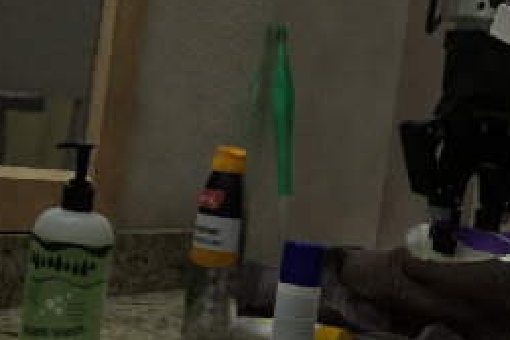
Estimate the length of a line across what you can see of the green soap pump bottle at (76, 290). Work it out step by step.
True size ~ 6.5 cm
Opposite edges: (26, 283), (105, 294)
Size in pixels = sqrt((105 - 26)**2 + (294 - 283)**2) = 80 px
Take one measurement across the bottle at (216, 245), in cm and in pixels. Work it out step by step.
True size ~ 5.2 cm
Opposite edges: (193, 242), (245, 249)
Size in pixels = sqrt((245 - 193)**2 + (249 - 242)**2) = 52 px
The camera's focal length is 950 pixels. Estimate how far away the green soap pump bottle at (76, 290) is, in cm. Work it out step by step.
Depth = focal length * true size / size in pixels = 950 * 6.5 / 80 = 77.2 cm
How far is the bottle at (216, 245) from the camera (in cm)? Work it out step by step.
Depth = focal length * true size / size in pixels = 950 * 5.2 / 52 = 95.0 cm
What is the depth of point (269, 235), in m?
1.46
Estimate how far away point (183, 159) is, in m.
1.24
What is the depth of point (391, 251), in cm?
104.4
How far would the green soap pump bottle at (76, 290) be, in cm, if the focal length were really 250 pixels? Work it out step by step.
Depth = focal length * true size / size in pixels = 250 * 6.5 / 80 = 20.3 cm
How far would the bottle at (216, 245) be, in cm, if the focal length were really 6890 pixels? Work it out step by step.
Depth = focal length * true size / size in pixels = 6890 * 5.2 / 52 = 689.0 cm
